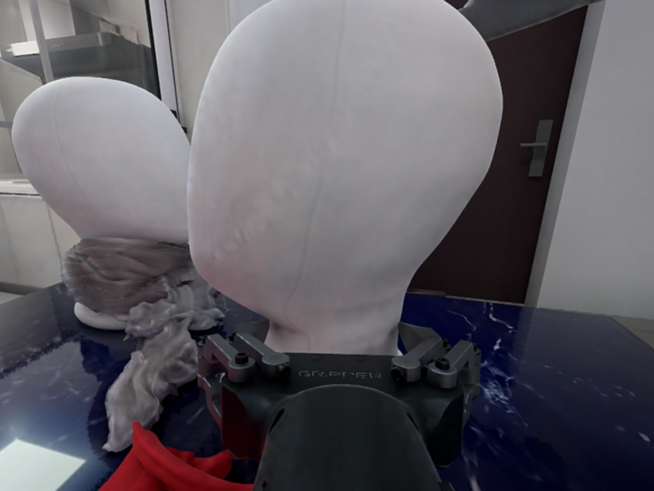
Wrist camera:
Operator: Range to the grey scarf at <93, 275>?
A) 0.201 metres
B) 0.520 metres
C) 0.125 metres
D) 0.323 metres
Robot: D
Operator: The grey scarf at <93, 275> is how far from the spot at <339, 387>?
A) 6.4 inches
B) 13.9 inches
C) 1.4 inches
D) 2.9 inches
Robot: B
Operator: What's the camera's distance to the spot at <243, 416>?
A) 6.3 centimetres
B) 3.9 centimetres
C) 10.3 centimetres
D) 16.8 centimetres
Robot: C
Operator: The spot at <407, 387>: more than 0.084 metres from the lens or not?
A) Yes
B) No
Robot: A
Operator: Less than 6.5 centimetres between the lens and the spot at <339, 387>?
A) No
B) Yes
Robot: A
